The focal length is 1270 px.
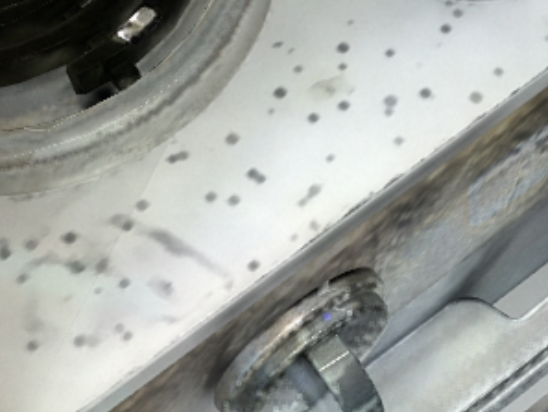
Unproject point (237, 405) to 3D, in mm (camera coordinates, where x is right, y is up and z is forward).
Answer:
(-10, -52, 329)

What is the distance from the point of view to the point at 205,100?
1.028ft

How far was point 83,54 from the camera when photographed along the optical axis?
303 mm

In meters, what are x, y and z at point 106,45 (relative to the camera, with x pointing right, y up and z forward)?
(-0.040, 0.038, 0.304)

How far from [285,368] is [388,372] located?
106 mm

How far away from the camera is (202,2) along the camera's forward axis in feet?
1.055

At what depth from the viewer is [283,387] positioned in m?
0.327

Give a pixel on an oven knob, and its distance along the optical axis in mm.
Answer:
(345, 333), 328 mm

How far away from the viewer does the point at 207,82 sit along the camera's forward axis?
311 mm

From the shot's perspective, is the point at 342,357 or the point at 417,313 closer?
the point at 342,357

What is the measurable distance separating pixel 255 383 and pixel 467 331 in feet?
0.400

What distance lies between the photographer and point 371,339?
34.7 cm

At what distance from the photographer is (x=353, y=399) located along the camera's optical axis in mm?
318

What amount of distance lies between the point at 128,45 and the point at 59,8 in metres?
0.023

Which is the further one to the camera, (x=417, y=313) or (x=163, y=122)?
(x=417, y=313)

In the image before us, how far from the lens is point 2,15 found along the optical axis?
1.016 ft
